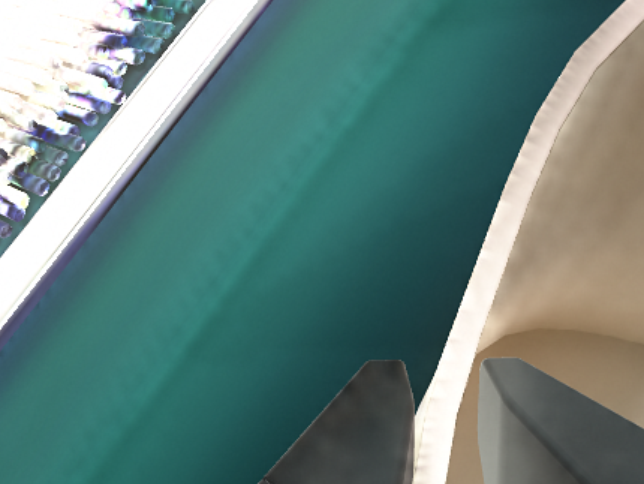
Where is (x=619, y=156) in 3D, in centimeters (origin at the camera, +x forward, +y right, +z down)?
(14.8, 4.4, -1.3)

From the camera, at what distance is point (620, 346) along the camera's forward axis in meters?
0.238

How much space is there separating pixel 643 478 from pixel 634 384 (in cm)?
16.9

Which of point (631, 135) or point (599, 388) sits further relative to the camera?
point (599, 388)

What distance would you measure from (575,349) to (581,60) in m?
0.143

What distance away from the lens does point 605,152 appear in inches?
5.62

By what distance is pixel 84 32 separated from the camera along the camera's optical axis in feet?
1.832

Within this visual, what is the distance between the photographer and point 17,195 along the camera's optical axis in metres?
0.503

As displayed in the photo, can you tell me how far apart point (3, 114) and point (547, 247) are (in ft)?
1.397

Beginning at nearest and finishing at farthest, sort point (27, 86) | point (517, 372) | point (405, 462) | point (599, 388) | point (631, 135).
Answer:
point (405, 462) → point (517, 372) → point (631, 135) → point (599, 388) → point (27, 86)

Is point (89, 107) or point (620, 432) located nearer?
point (620, 432)

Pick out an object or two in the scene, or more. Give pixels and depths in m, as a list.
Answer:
- thin white cylinders [83, 35]: 0.559 m

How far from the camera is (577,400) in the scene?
0.302ft

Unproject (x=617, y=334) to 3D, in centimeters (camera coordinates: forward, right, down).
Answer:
(23.7, 7.0, 2.2)

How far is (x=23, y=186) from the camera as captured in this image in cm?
51.2

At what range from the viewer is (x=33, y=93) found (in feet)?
1.786

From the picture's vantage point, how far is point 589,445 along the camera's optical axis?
81mm

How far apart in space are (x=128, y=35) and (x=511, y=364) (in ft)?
1.555
